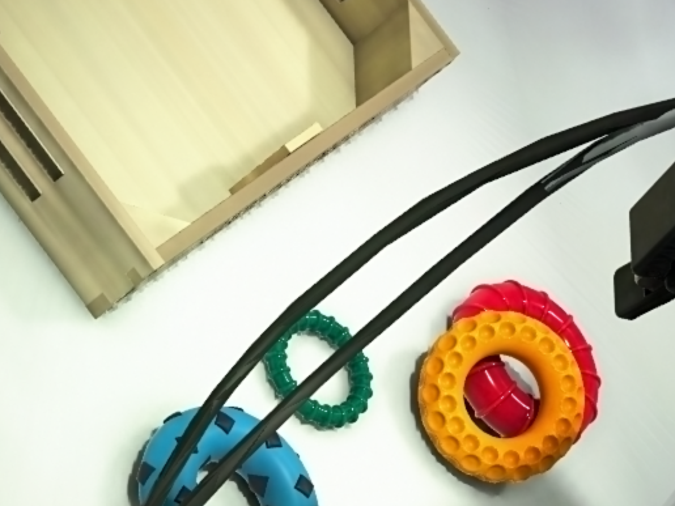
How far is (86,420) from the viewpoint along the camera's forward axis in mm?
1259

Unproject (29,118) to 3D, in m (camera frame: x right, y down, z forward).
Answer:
(-0.143, -0.062, 1.257)

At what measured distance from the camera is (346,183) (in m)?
1.438

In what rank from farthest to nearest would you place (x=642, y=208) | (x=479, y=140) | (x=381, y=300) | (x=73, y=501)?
(x=479, y=140)
(x=381, y=300)
(x=73, y=501)
(x=642, y=208)

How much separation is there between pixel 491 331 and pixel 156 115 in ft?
0.665

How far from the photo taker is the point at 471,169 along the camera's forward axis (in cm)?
150.5

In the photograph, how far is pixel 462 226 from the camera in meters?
1.479

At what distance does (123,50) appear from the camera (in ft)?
4.523

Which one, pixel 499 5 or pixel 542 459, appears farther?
pixel 499 5

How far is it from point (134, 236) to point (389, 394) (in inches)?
7.68

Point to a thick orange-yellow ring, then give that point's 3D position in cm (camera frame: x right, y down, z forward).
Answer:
(497, 331), at (8.2, 4.0, 138.8)

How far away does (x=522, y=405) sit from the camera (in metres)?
1.405

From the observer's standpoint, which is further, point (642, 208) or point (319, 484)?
point (319, 484)

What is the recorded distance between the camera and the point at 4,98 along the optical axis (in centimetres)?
127.2

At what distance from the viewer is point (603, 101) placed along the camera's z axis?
1.605 m

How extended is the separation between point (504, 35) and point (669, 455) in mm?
264

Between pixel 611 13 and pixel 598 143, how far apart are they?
0.861 m

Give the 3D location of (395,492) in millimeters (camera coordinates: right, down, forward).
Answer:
(29, 119, 1358)

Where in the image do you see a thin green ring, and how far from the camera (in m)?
(356, 364), 1.369 m
